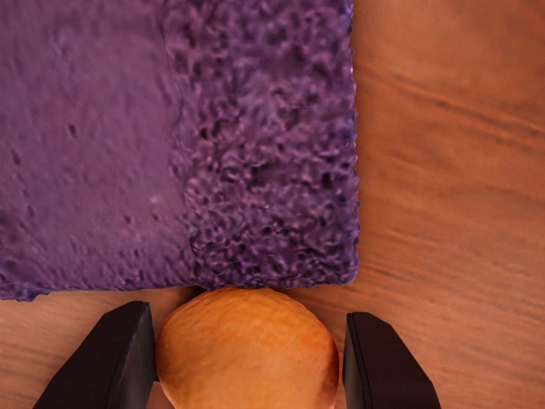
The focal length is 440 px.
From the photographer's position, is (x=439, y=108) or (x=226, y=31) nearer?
(x=226, y=31)

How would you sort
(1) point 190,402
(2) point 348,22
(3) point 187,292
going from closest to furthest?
(2) point 348,22 → (1) point 190,402 → (3) point 187,292

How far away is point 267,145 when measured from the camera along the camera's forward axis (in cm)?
10.4

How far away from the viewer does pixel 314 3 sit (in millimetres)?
90

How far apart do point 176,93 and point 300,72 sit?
0.028 meters

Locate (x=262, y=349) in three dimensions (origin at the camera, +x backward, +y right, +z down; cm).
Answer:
(-10.9, -0.2, 3.6)

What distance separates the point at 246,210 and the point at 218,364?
0.039 meters

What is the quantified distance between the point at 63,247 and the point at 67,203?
0.013 m

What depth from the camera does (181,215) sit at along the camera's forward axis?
0.366 feet

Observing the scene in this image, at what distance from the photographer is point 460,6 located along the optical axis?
0.108 metres

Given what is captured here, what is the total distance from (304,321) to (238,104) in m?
0.059

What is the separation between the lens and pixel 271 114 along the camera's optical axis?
10.0 centimetres

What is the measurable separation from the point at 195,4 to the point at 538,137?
0.316 ft

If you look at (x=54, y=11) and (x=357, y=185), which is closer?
(x=54, y=11)

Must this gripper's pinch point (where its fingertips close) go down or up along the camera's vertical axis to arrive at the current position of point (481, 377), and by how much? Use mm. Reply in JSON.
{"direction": "down", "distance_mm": 21}

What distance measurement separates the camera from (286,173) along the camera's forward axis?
106mm

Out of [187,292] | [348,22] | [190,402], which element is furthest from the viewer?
[187,292]

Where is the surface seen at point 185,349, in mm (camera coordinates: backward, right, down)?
(-113, -22, 37)

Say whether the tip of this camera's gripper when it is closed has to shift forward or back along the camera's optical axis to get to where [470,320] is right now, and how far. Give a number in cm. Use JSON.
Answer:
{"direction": "forward", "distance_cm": 1.8}

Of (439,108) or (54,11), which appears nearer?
(54,11)

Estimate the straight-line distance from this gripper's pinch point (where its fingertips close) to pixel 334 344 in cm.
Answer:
2.4

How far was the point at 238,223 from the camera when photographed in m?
0.111

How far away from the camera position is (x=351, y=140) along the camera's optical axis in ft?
0.340

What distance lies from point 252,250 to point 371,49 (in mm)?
59

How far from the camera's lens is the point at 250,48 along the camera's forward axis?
9.5cm

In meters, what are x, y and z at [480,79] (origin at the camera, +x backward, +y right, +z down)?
(-0.115, 0.054, -0.033)

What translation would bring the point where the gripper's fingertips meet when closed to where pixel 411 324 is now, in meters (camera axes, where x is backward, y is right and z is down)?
(-0.019, 0.052, 0.000)
